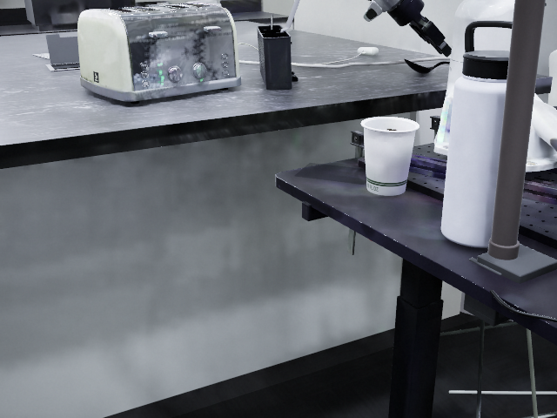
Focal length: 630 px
Q1. Estimate depth: the black utensil holder at <273, 73>. (Unit: meters) Tell me briefly.
A1. Close to 1.35 m.

Q2. For the point at <524, 309> and the point at <456, 24>, which is farther from the camera? Answer in a sentence.
A2. It would be the point at <456, 24>.

Q3. Give the depth of the point at <222, 163> relative to the camera. (Unit: meters) Tell me briefly.
A3. Depth: 1.74 m.

